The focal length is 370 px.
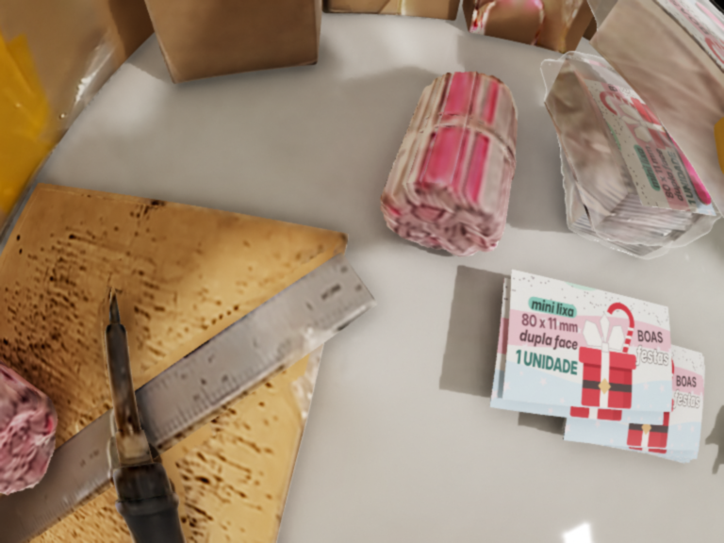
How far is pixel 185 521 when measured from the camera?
0.106 meters

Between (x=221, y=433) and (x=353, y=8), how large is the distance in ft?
0.919

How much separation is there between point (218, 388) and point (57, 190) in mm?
152

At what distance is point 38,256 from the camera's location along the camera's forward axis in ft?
0.463

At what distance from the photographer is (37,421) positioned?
9.4 centimetres

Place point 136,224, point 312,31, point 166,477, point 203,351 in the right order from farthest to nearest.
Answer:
point 312,31
point 136,224
point 203,351
point 166,477

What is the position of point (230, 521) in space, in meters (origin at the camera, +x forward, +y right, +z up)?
(0.108, -0.048, -0.091)

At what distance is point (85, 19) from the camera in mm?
143

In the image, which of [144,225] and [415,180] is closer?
[415,180]

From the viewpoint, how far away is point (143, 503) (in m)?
0.089

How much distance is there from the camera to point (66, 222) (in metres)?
0.149

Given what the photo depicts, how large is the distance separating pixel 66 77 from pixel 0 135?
0.189ft

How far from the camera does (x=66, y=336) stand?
12.8 centimetres

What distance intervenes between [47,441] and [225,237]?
0.396 feet

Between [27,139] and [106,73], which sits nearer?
[27,139]

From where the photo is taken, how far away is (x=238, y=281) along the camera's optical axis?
144 mm

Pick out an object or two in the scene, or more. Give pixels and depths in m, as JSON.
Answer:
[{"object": "printed card", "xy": [667, 435], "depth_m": 0.115}, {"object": "metal ruler", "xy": [331, 299], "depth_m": 0.142}]

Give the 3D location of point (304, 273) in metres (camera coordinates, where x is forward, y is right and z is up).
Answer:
(0.147, -0.023, -0.001)
